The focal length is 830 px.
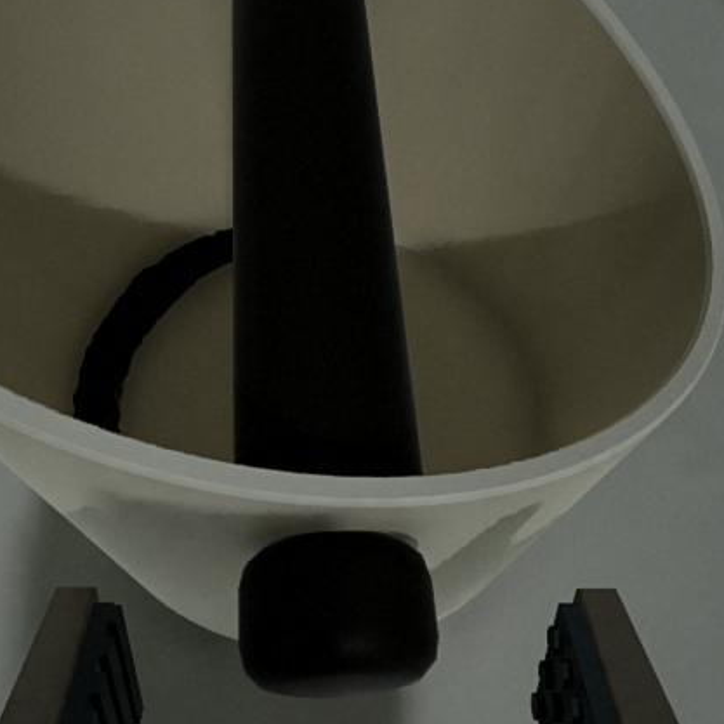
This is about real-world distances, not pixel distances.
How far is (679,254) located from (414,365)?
92 millimetres

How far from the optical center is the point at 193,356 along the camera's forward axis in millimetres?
235

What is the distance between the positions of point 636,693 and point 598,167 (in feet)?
0.445

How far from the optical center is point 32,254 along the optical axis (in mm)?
191

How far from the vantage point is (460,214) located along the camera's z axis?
0.238 meters

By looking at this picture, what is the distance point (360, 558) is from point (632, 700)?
0.103ft

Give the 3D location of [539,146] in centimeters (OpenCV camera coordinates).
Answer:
(4.2, -5.1, 20.4)

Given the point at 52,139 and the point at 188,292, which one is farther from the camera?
the point at 188,292

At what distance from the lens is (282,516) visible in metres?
0.092

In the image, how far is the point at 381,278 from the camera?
11.8 cm

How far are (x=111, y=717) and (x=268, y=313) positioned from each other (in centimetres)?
5.4

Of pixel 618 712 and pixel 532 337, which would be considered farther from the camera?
pixel 532 337

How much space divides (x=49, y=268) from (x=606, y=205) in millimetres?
131

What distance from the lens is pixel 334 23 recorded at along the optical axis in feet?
0.467

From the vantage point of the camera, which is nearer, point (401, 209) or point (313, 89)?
point (313, 89)

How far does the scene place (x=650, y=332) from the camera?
164 millimetres

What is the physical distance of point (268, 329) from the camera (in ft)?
0.365

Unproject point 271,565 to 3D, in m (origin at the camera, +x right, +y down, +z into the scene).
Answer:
(-0.011, 0.024, 0.096)

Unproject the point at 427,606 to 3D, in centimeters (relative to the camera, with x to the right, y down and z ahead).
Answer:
(0.8, 2.9, 9.8)

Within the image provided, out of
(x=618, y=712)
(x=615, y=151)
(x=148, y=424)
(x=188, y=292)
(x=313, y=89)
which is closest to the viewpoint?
(x=618, y=712)

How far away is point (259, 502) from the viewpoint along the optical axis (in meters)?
0.087

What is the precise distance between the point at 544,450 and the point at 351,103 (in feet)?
0.389

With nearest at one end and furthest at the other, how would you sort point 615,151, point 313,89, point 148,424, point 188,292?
point 313,89, point 615,151, point 148,424, point 188,292
